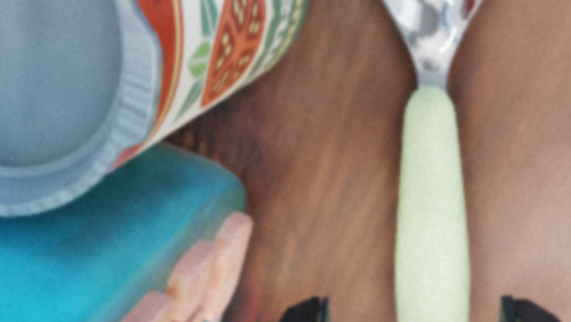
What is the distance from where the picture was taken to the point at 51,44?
89 mm

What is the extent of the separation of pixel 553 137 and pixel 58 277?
0.122m

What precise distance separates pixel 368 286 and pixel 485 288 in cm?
3.9

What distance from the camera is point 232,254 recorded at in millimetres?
158

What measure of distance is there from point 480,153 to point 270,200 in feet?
0.226

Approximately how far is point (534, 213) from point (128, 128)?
0.118 metres

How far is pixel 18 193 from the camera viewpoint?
0.098 metres

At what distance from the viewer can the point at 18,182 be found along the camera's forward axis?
0.100 m

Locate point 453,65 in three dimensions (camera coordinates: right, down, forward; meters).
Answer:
(0.046, -0.026, 0.143)

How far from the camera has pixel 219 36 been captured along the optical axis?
0.334 feet

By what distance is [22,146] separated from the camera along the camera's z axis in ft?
0.324

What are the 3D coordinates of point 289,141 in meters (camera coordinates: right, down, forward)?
(0.002, -0.006, 0.168)

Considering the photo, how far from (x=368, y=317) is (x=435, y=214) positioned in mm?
59

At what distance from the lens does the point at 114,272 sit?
105 mm

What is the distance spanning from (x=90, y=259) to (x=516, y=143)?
0.110 meters

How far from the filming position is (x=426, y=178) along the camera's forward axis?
0.141m

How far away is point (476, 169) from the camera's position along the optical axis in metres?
0.151

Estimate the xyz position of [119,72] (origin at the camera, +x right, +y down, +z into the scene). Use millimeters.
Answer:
(-23, -13, 87)
